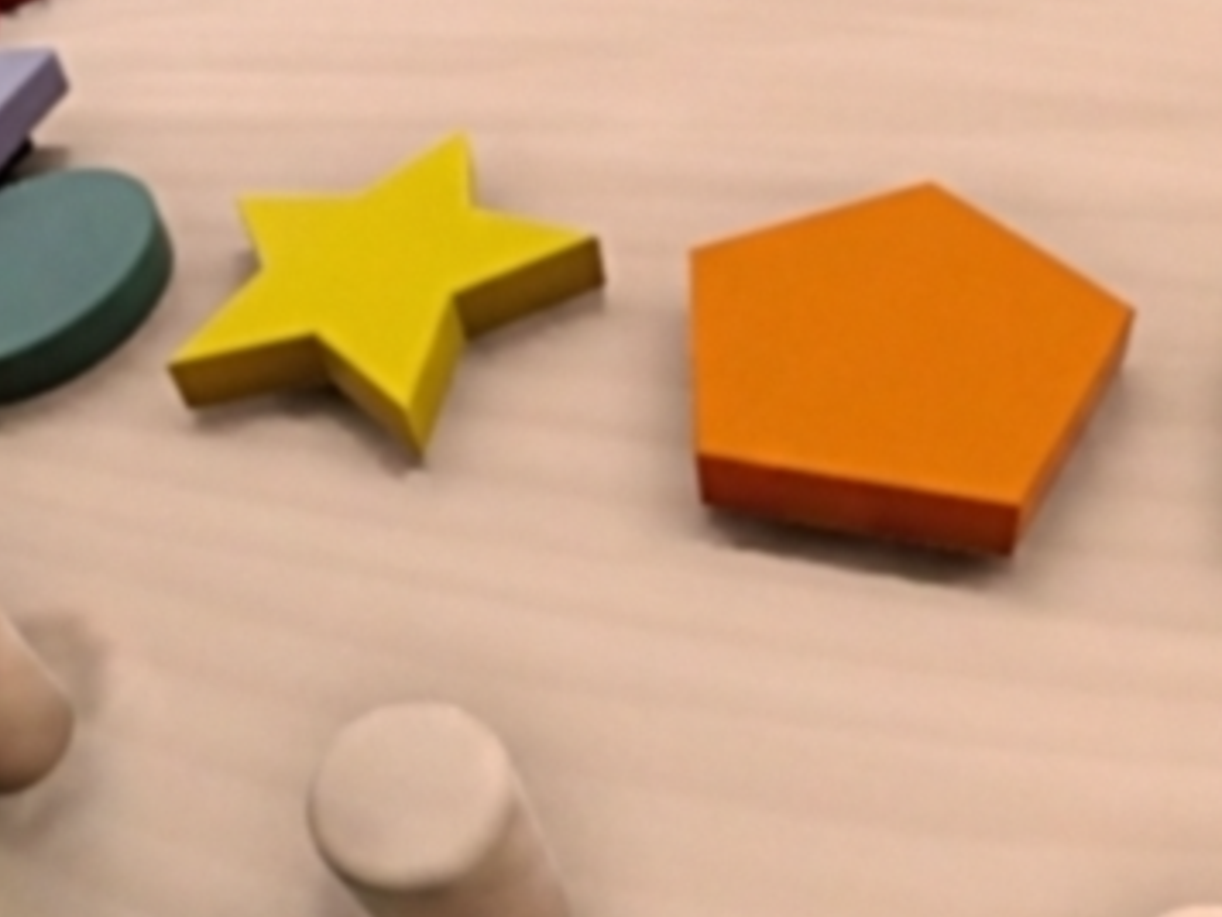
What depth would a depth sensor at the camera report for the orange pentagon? 86 mm
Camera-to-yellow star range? 102 mm
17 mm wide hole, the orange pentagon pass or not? no
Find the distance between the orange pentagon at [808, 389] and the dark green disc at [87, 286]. 67 mm
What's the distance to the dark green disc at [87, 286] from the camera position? 107 mm
